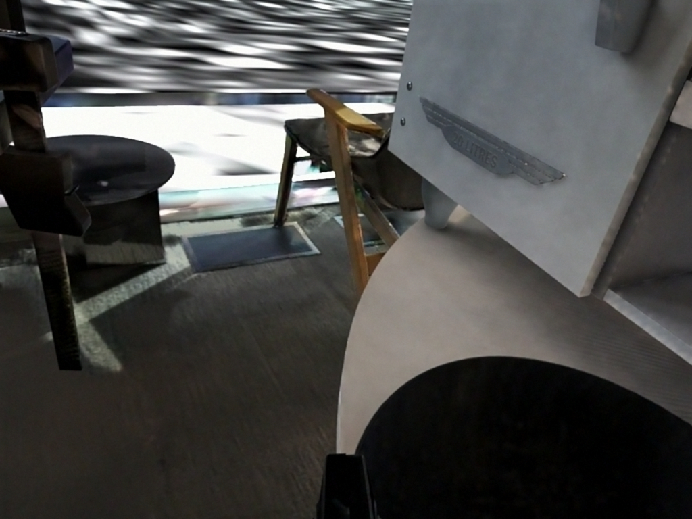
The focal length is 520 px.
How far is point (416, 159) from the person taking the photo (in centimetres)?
46.6

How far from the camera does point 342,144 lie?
1.465m

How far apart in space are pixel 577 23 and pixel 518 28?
0.156 feet

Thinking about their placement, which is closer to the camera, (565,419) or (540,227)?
(565,419)

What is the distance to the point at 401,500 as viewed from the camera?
0.216 m

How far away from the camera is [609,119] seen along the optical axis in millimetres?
288

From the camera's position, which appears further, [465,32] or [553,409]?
[465,32]

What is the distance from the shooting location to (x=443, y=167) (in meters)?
0.431

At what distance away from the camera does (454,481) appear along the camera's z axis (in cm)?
23.5

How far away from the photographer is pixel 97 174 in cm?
133.9

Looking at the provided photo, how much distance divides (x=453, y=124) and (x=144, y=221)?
4.601 ft

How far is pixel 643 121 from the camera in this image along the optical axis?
27.0 cm

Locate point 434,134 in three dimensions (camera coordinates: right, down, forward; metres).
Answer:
(0.074, -0.105, 0.436)

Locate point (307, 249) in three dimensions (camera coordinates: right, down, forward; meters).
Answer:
(-0.138, -0.038, 1.884)

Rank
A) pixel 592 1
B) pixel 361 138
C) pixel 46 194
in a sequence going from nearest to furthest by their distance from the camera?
pixel 592 1 < pixel 46 194 < pixel 361 138

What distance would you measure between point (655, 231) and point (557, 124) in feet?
0.280

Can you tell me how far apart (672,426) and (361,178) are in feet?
4.380
